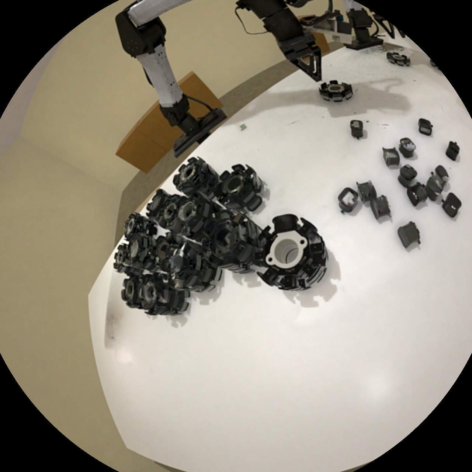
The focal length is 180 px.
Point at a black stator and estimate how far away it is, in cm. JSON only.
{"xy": [219, 229], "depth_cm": 25.7}
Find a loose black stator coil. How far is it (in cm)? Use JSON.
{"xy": [377, 205], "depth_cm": 18.7}
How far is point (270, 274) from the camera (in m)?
0.198
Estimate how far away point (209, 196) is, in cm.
37.8
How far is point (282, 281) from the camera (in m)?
0.237
